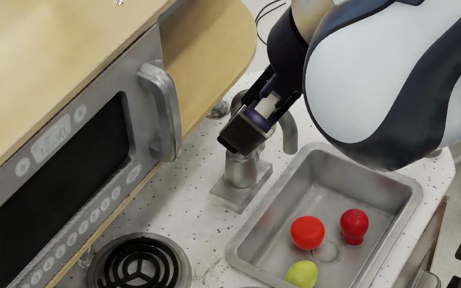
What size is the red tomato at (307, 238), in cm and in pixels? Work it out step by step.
Actual size ≈ 4.8 cm
Edges: (307, 216), (307, 250)
Apparent size = 250 − 216 = 34 px
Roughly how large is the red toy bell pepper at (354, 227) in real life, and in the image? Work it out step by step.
Actual size ≈ 5.3 cm
Edges: (354, 208), (354, 245)
Apparent size = 245 − 208 = 37 px
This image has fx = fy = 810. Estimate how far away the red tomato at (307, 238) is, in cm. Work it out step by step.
Distance = focal length × actual size ÷ apparent size = 810 × 4.8 ÷ 34 = 114.4 cm
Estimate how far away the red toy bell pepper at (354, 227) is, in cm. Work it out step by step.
Distance = focal length × actual size ÷ apparent size = 810 × 5.3 ÷ 37 = 116.0 cm
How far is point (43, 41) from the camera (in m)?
0.708
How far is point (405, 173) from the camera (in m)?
1.151
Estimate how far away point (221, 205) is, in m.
1.121
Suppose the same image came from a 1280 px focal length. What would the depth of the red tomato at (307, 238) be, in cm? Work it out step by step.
Distance = focal length × actual size ÷ apparent size = 1280 × 4.8 ÷ 34 = 180.7 cm
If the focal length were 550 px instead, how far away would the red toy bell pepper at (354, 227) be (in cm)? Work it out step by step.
Distance = focal length × actual size ÷ apparent size = 550 × 5.3 ÷ 37 = 78.8 cm
